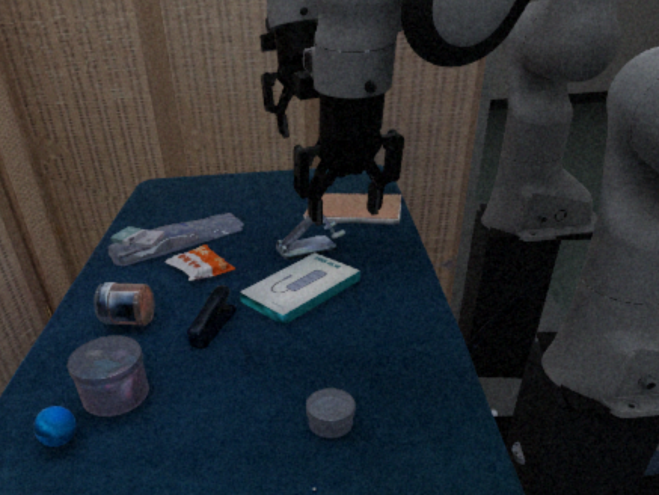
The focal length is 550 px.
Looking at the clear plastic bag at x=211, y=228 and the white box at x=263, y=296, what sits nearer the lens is the white box.
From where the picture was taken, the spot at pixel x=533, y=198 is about 114.2 centimetres away.
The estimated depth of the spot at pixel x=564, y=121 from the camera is 110.6 centimetres.
